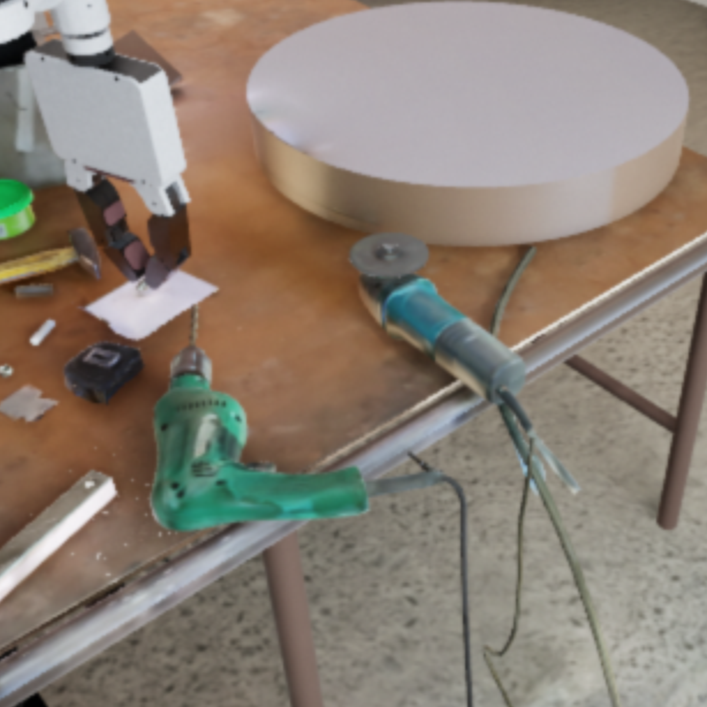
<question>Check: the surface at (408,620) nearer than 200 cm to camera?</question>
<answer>yes</answer>
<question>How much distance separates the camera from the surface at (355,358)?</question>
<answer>That's 116 cm.</answer>
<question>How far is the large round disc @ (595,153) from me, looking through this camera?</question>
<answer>Looks like 133 cm.</answer>
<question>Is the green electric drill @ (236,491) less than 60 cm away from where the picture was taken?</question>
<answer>no</answer>
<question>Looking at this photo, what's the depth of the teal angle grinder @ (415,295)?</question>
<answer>Somewhere near 114 cm.</answer>
